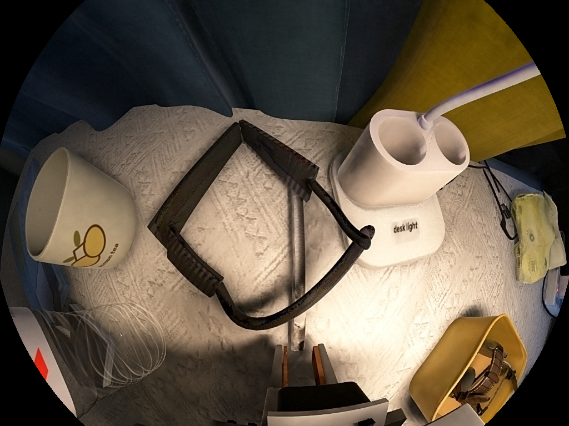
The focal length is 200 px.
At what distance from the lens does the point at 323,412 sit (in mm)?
27

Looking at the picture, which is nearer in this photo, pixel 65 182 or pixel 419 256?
pixel 65 182

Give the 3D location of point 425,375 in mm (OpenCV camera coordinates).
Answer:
(121, 139, 100)

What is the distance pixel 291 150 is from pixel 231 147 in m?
0.053

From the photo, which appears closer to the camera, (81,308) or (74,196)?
(74,196)

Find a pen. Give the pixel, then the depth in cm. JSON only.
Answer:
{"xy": [299, 224], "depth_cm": 14.3}

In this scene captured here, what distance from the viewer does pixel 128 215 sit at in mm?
136

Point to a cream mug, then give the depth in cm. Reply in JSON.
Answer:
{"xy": [74, 201], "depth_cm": 7.7}

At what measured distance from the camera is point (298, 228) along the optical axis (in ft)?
0.466

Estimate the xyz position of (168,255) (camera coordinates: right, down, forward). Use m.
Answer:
(-0.089, 0.033, 0.134)

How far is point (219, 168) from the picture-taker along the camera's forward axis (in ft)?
0.523

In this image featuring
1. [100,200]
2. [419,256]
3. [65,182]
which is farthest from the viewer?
[419,256]

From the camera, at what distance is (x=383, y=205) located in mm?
145

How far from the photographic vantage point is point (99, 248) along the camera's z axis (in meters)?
0.105

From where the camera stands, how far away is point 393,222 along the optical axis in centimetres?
14.3

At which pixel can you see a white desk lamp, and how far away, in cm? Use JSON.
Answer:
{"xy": [409, 168], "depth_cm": 9.2}

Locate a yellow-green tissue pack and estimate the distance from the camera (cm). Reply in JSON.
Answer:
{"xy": [512, 210], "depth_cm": 14.9}

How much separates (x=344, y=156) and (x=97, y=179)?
0.198 metres

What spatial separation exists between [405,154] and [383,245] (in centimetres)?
6.9

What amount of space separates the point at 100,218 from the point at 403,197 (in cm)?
22.2

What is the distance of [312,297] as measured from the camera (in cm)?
10.1
